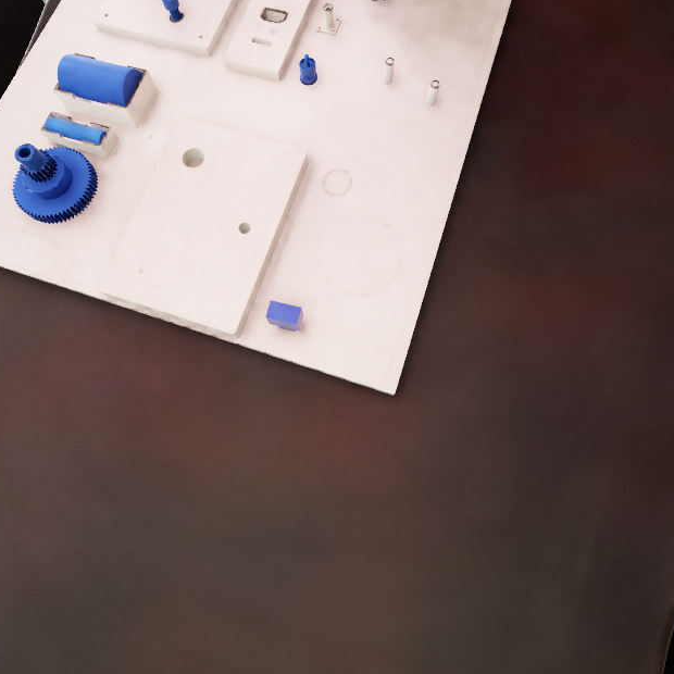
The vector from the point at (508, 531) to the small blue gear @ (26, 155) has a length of 16.2 in.
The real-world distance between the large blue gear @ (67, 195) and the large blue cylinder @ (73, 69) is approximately 3.9 in.
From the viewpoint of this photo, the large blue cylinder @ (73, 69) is 13.2 in away.
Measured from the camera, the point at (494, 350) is 12.4 in away.
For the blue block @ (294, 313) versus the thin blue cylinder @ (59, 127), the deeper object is the thin blue cylinder.
